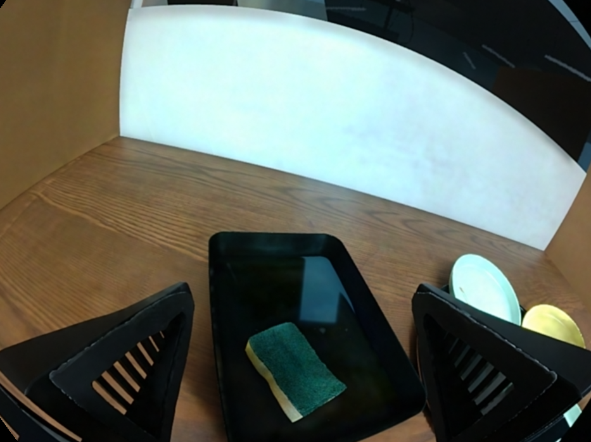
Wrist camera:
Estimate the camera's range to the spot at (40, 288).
19.2 cm

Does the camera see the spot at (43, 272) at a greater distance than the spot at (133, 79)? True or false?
false

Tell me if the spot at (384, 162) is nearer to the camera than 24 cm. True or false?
false

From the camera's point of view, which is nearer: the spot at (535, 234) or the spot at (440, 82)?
the spot at (440, 82)

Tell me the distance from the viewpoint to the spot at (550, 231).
62.9 cm

